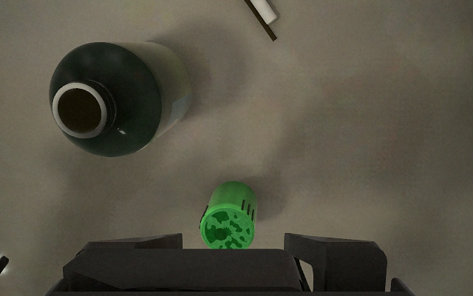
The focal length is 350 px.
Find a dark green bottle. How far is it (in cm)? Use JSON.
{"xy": [126, 114], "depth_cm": 17.3}
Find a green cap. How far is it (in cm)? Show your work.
Position in the image: (230, 199)
Edge pixels: (203, 212), (256, 218)
Apparent size = √((256 − 203)² + (218 − 212)²) = 53 px
Physical size ≈ 3.7 cm
Distance = focal length × physical size / apparent size = 350 × 3.7 / 53 = 24.4 cm
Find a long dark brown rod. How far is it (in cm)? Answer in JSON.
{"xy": [270, 32], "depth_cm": 23.6}
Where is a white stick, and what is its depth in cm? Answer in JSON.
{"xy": [263, 12], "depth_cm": 22.9}
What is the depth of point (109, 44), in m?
0.173
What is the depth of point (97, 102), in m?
0.229
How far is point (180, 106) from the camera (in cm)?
21.9
